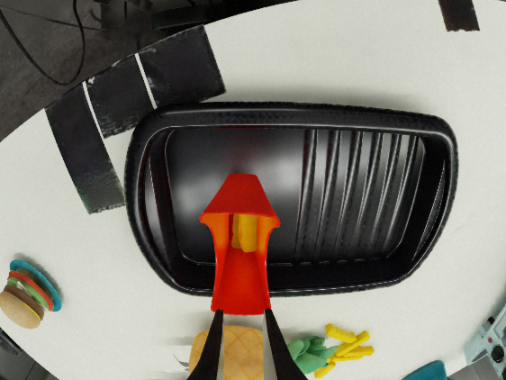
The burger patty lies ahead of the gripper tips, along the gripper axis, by 84 mm.
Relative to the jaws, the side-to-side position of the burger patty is 259 mm left.
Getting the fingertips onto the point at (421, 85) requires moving 140 mm right, 112 mm up and 86 mm forward.
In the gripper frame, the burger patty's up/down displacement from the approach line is 119 mm down.
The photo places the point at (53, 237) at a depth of 224 mm.
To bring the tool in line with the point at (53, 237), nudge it left.
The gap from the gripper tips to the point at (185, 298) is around 164 mm.
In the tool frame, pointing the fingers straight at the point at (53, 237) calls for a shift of 203 mm left and 40 mm down.
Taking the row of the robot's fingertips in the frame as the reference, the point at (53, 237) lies above it.
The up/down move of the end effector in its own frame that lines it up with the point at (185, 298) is 103 mm down.
